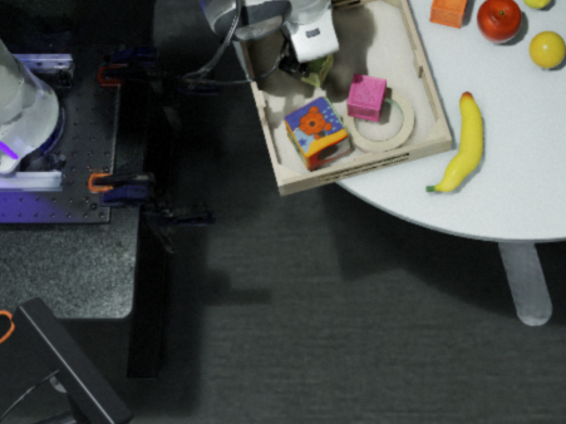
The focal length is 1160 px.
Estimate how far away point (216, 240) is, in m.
2.561
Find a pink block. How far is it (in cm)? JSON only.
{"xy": [364, 87], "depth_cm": 180.2}
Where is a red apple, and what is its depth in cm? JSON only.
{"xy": [500, 15], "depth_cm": 184.1}
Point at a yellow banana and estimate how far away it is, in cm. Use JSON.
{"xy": [473, 153], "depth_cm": 180.0}
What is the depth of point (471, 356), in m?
2.462
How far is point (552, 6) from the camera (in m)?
1.923
